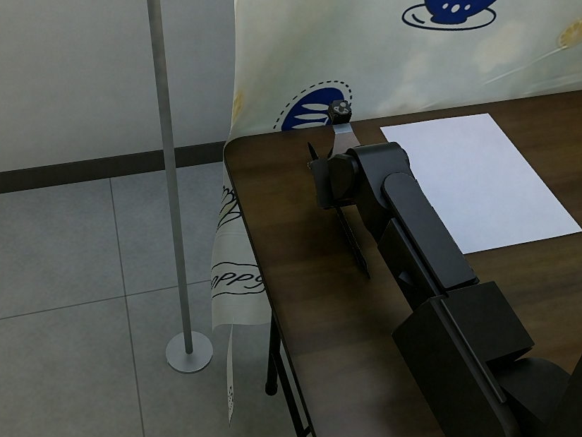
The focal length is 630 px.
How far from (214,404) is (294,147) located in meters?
0.76

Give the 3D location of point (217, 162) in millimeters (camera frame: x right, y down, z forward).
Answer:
(-249, -189, 2112)

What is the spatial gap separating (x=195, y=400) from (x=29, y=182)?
922 mm

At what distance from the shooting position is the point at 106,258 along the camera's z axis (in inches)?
70.79

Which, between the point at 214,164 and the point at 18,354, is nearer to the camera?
the point at 18,354

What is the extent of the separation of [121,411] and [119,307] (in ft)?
0.99

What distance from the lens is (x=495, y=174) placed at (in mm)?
1025

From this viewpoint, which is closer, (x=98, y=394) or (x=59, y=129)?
(x=98, y=394)

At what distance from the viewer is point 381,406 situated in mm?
734

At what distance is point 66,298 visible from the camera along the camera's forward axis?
1.69 meters

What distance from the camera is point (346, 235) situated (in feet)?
3.00

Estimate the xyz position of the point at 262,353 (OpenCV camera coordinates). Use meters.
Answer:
(-0.075, 0.348, 1.618)

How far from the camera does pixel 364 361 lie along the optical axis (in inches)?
30.45

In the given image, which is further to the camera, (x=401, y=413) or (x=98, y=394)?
(x=98, y=394)

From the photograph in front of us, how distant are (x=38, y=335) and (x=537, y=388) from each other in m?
1.36

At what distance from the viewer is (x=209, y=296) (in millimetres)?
1729

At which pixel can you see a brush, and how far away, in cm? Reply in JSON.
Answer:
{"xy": [351, 239], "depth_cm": 89.5}

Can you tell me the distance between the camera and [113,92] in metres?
1.82
